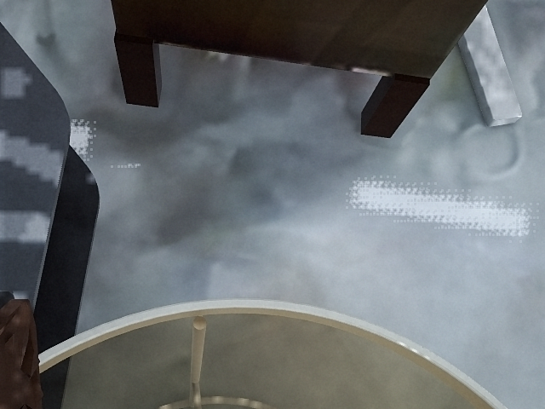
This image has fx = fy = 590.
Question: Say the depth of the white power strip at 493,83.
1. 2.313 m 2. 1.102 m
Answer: 2. 1.102 m

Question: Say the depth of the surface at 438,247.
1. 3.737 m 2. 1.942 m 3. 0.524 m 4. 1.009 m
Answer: 4. 1.009 m

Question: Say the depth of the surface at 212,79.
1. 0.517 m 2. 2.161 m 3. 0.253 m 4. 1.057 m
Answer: 4. 1.057 m

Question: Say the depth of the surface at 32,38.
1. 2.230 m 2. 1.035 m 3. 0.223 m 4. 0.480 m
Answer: 2. 1.035 m

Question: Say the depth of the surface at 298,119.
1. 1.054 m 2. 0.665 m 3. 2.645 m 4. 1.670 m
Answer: 1. 1.054 m

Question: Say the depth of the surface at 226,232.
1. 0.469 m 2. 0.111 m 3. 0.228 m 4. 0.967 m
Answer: 4. 0.967 m

